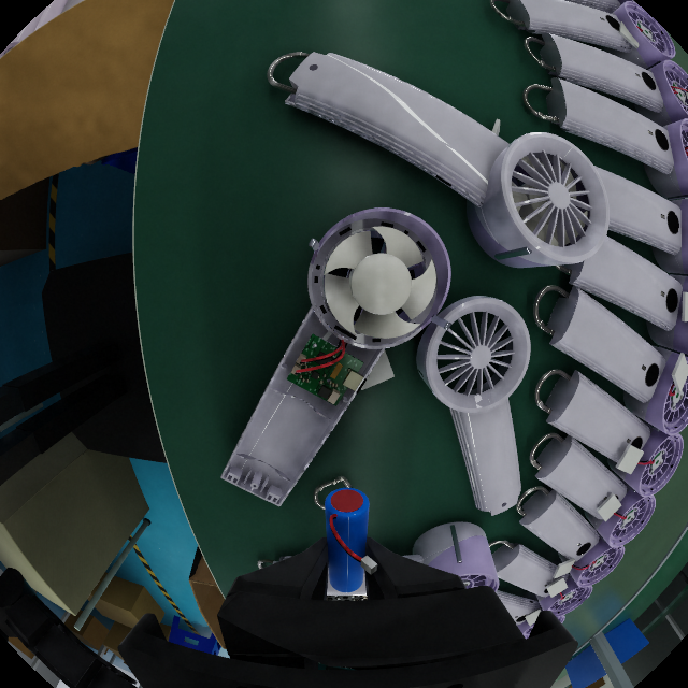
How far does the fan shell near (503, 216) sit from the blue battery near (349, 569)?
Approximately 17 cm.

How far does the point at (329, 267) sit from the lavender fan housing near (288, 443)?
Approximately 11 cm.

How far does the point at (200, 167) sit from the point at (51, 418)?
Approximately 65 cm.

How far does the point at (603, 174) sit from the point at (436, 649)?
Approximately 24 cm.

